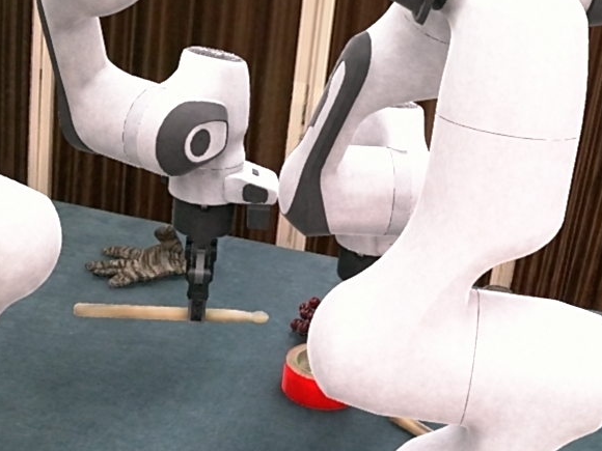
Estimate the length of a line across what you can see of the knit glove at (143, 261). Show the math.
True size ≈ 13.1 cm
Endpoints: (103, 277), (182, 246)
Apparent size = √((182 − 103)² + (277 − 246)²) = 85 px
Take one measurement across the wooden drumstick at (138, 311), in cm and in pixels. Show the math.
True size ≈ 13.9 cm
Endpoints: (73, 309), (187, 314)
Apparent size = √((187 − 73)² + (314 − 309)²) = 114 px
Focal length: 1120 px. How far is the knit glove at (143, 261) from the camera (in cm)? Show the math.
Depth = focal length × true size / apparent size = 1120 × 13.1 / 85 = 172.6 cm
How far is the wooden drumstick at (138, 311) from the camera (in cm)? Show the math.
Depth = focal length × true size / apparent size = 1120 × 13.9 / 114 = 136.6 cm
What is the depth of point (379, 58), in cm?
104.2
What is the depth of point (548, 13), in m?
0.787
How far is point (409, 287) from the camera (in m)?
0.843
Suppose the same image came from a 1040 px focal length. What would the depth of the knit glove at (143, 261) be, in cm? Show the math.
Depth = focal length × true size / apparent size = 1040 × 13.1 / 85 = 160.3 cm
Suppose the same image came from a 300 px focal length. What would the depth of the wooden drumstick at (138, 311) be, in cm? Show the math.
Depth = focal length × true size / apparent size = 300 × 13.9 / 114 = 36.6 cm
